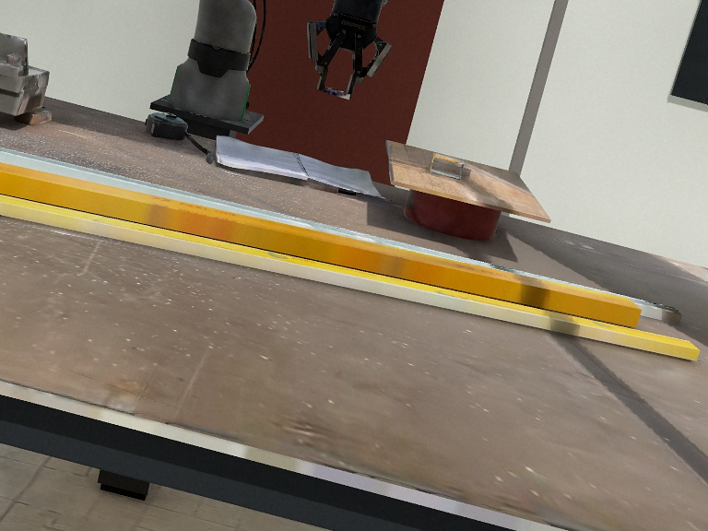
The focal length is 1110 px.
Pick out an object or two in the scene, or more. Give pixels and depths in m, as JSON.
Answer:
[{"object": "wooden board", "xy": [506, 196], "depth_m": 1.674}, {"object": "white notebook", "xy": [255, 165], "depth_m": 1.777}, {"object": "long yellow bar", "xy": [490, 280], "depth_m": 1.402}]

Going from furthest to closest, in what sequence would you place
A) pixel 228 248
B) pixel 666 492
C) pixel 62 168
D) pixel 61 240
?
pixel 62 168, pixel 228 248, pixel 61 240, pixel 666 492

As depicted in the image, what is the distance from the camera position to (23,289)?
1000mm

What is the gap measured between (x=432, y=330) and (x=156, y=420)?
0.461 meters

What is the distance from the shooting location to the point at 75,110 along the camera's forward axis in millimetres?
1940

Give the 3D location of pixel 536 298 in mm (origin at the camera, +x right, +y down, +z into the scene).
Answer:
(234, 42, 1416)

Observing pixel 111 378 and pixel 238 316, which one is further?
pixel 238 316

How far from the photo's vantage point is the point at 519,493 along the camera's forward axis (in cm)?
84.3

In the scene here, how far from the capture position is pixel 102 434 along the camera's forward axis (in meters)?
0.835

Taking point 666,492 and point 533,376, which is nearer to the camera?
point 666,492

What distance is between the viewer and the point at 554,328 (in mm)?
1318

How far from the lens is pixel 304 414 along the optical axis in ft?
2.906

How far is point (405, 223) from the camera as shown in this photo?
172.1 cm

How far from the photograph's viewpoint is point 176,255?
1232 mm

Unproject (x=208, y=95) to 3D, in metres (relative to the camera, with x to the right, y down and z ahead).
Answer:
(-0.278, -0.325, 2.115)

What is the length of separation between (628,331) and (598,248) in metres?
0.598

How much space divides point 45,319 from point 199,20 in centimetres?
127.5

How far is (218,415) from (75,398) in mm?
107
